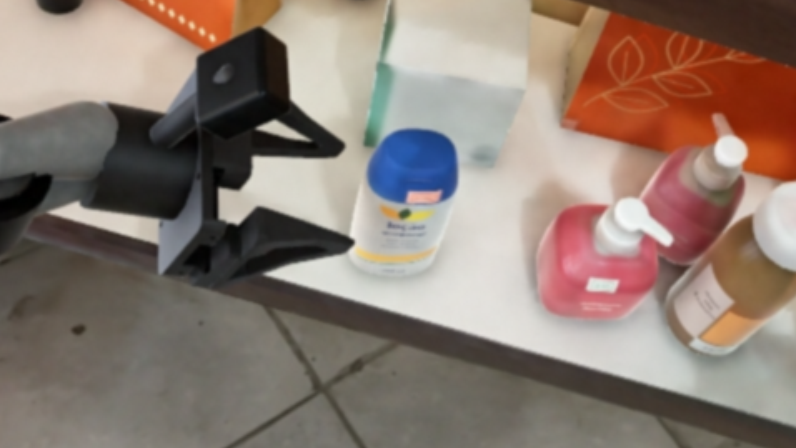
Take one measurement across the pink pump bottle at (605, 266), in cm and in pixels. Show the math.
True size ≈ 8.2 cm
Opposite edges: (539, 245), (654, 283)
Size in pixels = sqrt((654 - 539)^2 + (283 - 245)^2) = 121 px
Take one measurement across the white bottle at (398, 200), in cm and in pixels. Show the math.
True size ≈ 5.7 cm
Opposite edges: (360, 191), (450, 213)
Size in pixels = sqrt((450 - 360)^2 + (213 - 191)^2) = 93 px
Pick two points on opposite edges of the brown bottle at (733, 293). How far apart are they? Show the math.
True size ≈ 5.7 cm
Opposite edges: (699, 259), (764, 324)
Size in pixels = sqrt((764 - 699)^2 + (324 - 259)^2) = 92 px
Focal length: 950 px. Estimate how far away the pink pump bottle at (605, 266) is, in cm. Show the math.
Depth = focal length * true size / size in pixels = 950 * 8.2 / 121 = 64.4 cm
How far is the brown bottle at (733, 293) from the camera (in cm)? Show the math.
Depth = focal length * true size / size in pixels = 950 * 5.7 / 92 = 58.9 cm
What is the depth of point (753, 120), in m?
0.704
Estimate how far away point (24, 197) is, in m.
0.433
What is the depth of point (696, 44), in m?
0.651
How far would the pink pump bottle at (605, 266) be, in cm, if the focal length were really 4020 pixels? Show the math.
Depth = focal length * true size / size in pixels = 4020 * 8.2 / 121 = 272.4 cm
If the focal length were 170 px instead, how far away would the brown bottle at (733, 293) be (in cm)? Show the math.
Depth = focal length * true size / size in pixels = 170 * 5.7 / 92 = 10.5 cm
